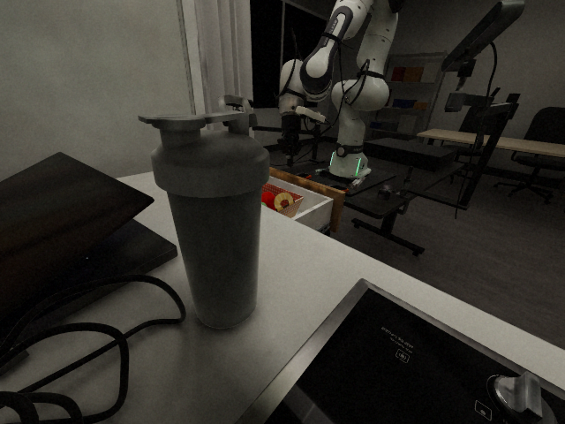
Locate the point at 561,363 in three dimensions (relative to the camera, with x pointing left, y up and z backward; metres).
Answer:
(-0.301, -0.163, -0.248)

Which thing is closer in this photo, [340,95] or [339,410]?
[339,410]

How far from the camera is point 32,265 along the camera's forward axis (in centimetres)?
25.5

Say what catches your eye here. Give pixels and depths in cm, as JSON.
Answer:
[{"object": "hob knob", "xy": [526, 405], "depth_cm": 19.0}, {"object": "shaker bottle", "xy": [224, 226], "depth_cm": 19.4}]

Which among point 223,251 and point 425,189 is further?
point 425,189

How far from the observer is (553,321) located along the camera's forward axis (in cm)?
136.4

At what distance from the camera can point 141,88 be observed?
68.4 centimetres

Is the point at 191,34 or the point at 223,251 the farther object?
the point at 191,34

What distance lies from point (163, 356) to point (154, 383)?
0.081 ft

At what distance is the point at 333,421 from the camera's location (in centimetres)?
19.0

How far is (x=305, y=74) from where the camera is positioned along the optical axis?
702 mm

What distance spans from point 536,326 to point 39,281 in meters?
2.11

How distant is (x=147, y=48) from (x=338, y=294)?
2.696 ft

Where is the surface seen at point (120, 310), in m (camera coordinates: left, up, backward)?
(0.195, -0.118, -0.277)

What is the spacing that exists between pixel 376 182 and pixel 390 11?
636 millimetres

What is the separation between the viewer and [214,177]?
0.542ft

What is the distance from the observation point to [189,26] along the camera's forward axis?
0.72 meters

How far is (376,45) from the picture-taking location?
2.801 feet
